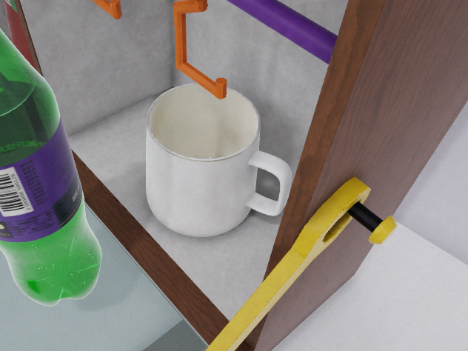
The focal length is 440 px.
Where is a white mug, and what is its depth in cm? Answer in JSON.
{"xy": [220, 178], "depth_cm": 30.8}
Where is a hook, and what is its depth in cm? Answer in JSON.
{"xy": [218, 90], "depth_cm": 23.5}
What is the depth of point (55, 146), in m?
0.213
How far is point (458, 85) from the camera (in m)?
0.211
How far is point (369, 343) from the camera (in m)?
0.379
